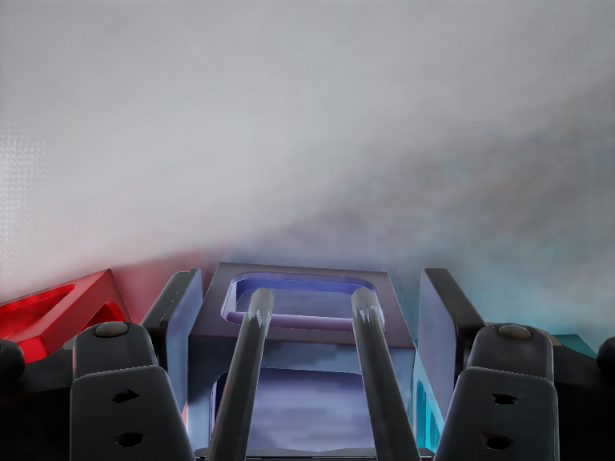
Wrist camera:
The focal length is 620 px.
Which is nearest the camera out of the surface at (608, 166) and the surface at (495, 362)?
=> surface at (495, 362)
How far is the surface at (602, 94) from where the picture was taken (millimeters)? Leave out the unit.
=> 153
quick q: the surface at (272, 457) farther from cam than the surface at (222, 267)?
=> nope
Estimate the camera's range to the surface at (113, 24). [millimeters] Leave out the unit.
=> 149
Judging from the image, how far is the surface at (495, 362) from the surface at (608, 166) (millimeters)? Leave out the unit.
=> 92
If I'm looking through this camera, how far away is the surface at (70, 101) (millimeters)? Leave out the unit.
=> 153
